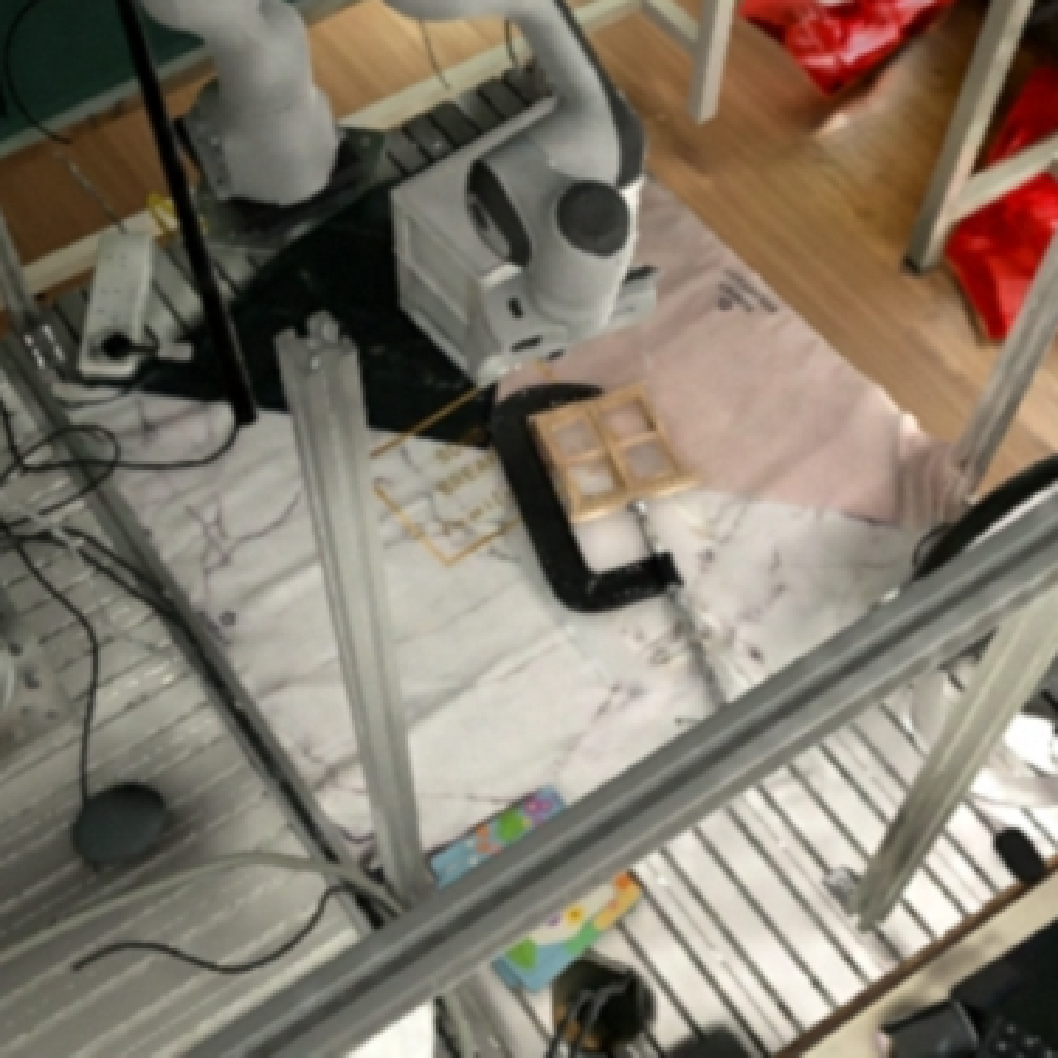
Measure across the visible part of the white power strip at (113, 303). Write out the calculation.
Actual size ≈ 6.9 cm
Opposite edges: (90, 300), (145, 309)
Apparent size = √((145 − 90)² + (309 − 300)²) = 56 px
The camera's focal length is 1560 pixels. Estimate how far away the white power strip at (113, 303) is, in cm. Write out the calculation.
Depth = focal length × actual size ÷ apparent size = 1560 × 6.9 ÷ 56 = 192.2 cm
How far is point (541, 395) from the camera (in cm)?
180.6
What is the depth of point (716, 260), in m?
1.914
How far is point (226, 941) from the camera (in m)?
1.449
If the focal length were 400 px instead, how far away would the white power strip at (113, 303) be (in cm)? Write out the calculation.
Depth = focal length × actual size ÷ apparent size = 400 × 6.9 ÷ 56 = 49.3 cm
